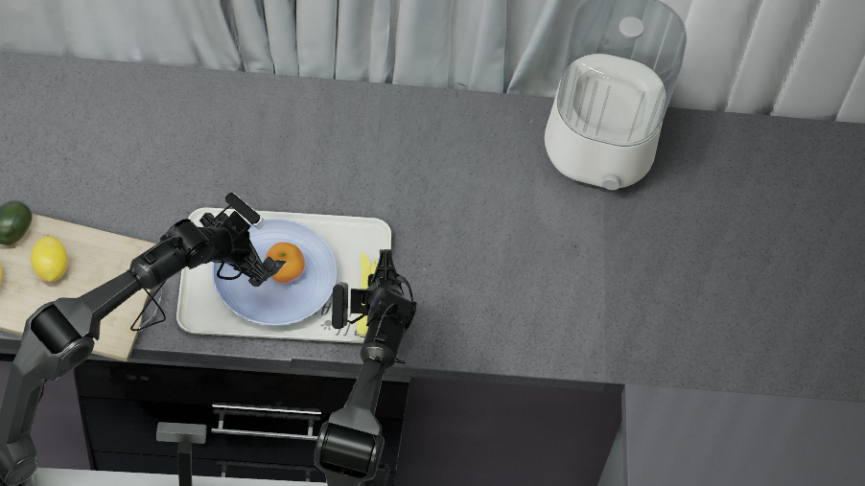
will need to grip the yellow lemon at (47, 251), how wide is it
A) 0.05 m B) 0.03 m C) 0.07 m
C)
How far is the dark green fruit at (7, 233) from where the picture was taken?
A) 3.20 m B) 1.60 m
A)
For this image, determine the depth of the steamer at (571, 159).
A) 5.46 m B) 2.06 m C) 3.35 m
C)
